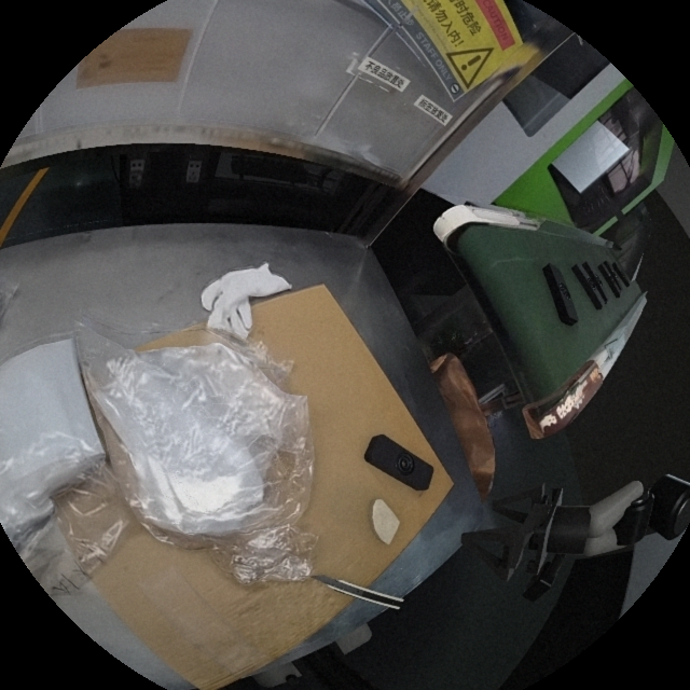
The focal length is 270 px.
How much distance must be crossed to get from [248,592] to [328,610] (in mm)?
112

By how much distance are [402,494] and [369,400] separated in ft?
0.53

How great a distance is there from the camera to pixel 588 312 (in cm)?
41.8

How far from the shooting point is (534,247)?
0.44 m

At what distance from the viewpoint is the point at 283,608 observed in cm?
21.0

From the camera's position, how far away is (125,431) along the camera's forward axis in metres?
0.20

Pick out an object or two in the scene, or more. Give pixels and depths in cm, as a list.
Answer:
- white glove [217, 297]: 35.4 cm
- clear plastic bag [168, 587]: 15.4 cm
- trimming knife [352, 589]: 25.5 cm

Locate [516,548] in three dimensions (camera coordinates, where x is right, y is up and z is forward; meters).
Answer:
(0.163, -0.193, 0.164)

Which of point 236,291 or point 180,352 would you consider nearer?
point 180,352

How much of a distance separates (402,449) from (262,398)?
0.776ft

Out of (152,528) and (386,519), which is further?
(386,519)

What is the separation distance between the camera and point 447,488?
412mm

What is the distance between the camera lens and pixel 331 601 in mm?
239

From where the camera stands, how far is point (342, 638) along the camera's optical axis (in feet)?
1.69

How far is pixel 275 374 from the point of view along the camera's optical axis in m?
0.36

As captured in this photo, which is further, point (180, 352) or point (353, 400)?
point (353, 400)

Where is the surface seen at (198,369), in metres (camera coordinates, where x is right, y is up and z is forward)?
(-0.156, -0.026, 0.256)

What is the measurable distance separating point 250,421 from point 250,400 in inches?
0.85
